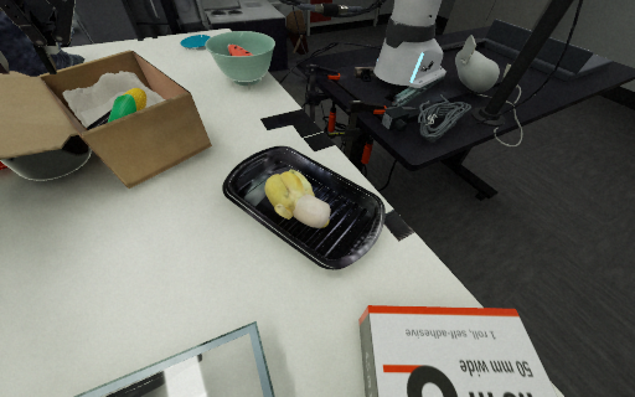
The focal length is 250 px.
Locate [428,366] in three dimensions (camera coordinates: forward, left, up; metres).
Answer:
(0.228, -0.102, -0.154)

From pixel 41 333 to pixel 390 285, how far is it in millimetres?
412

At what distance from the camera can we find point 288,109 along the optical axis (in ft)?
1.949

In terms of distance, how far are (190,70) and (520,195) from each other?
5.954 ft

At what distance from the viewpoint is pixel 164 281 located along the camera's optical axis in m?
0.324

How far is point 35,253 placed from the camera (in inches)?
13.35

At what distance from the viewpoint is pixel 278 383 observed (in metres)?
0.261

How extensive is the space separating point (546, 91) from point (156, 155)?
3.728 feet

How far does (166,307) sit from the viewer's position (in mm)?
304

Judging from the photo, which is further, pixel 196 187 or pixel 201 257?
pixel 196 187

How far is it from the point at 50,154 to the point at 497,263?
158.5cm

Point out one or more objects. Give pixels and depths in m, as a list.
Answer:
- blue disc [196, 40]: 0.823 m
- yellow toy [282, 192]: 0.371 m
- green bowl [262, 58]: 0.594 m
- brown box [30, 127]: 0.320 m

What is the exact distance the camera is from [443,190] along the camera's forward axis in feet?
4.948

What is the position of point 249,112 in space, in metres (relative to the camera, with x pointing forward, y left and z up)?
(0.580, 0.157, 0.201)

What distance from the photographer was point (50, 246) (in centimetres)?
34.7

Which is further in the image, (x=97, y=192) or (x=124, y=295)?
(x=97, y=192)

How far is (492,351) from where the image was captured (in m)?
0.238

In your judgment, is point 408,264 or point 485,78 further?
point 485,78
